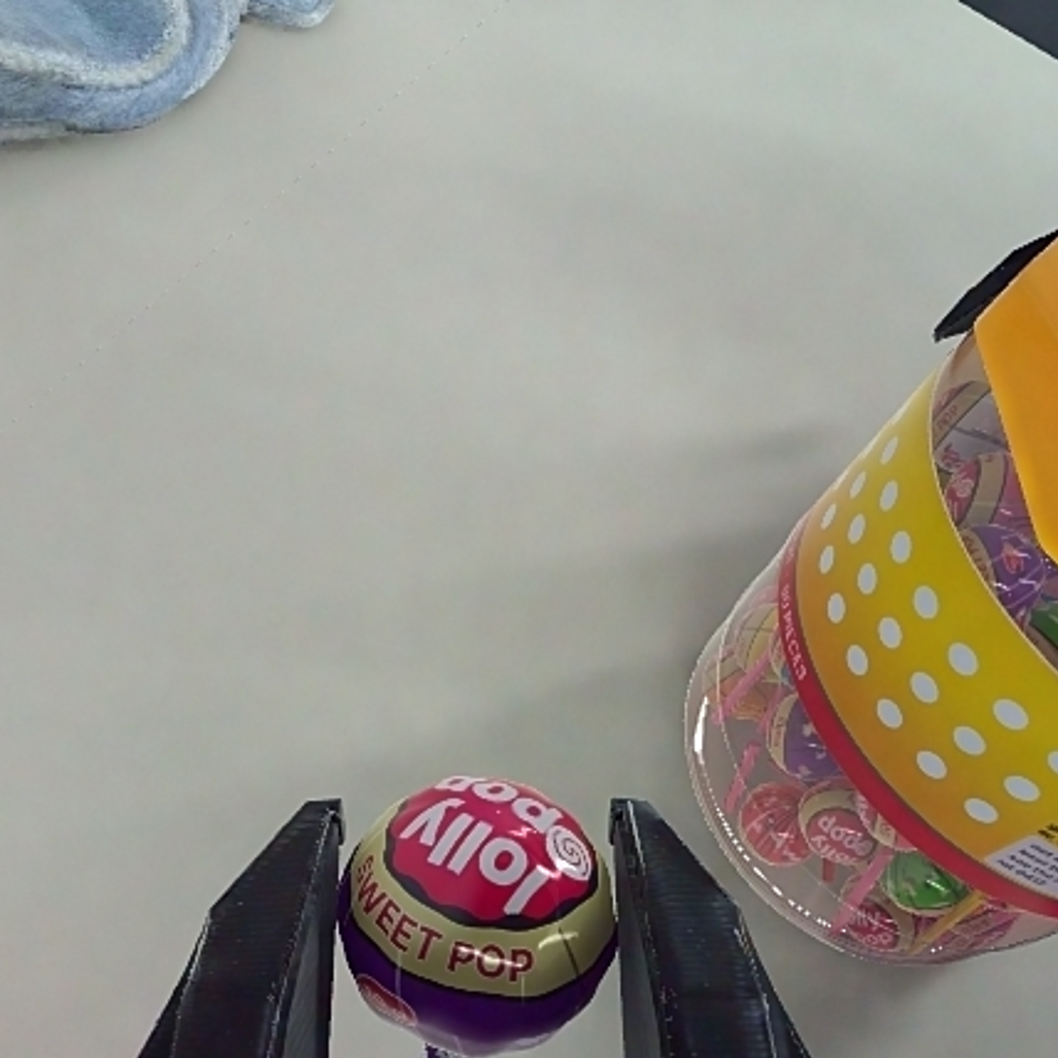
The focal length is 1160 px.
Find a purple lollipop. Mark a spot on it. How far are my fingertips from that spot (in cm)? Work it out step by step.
Where the fingertips would meet: at (476, 817), depth ~ 11.7 cm
Purple lollipop: at (436, 918), depth ~ 9.8 cm
Ahead = object depth - fingertip depth = 9.8 - 11.7 = -1.9 cm
Right of the fingertips ~ -0.3 cm
Down from the fingertips ~ 0.5 cm
Distance = sqrt(ahead**2 + right**2 + down**2) = sqrt((-1.9)**2 + (-0.3)**2 + 0.5**2) = 2.0 cm
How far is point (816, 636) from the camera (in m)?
0.304
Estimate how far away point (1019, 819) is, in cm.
26.9
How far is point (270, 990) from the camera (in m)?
0.088
